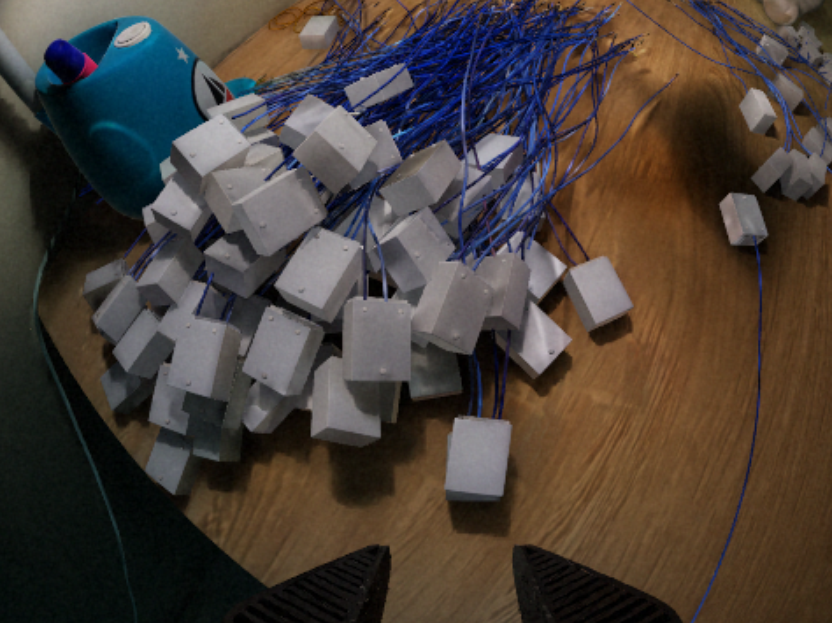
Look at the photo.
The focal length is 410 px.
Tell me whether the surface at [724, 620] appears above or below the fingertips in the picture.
Below.
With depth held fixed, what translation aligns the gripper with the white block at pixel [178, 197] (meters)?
Left 0.130 m, up 0.117 m.
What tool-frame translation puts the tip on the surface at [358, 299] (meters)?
Left 0.036 m, up 0.071 m, forward 0.059 m.
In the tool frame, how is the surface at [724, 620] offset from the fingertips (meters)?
Right 0.161 m, down 0.124 m, forward 0.037 m.
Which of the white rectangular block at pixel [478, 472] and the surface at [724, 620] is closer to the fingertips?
The white rectangular block at pixel [478, 472].
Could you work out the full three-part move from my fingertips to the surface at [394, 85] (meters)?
Left 0.033 m, up 0.186 m, forward 0.118 m.
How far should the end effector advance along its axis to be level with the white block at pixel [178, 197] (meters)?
0.065 m.
